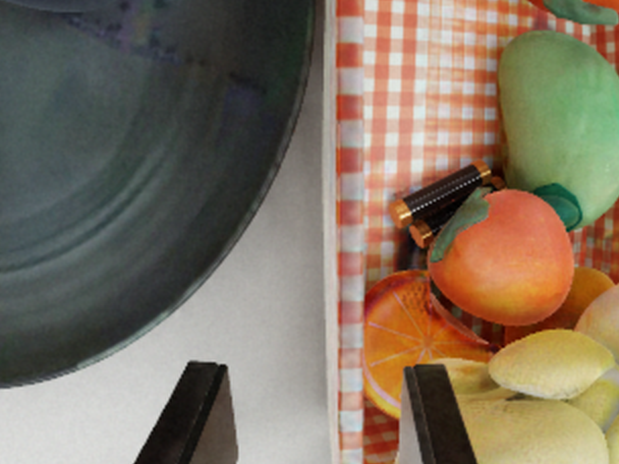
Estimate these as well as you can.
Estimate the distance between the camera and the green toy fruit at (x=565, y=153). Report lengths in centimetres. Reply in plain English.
The camera depth at the green toy fruit at (x=565, y=153) is 17.7 cm.
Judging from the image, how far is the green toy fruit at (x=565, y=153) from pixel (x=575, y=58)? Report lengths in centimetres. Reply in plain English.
The segment joining the green toy fruit at (x=565, y=153) and pixel (x=575, y=58) has a length of 3.6 cm.
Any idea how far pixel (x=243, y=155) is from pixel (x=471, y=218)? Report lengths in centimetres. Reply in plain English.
Measured point to point, pixel (x=243, y=155) and pixel (x=471, y=218) are 8.1 cm apart.
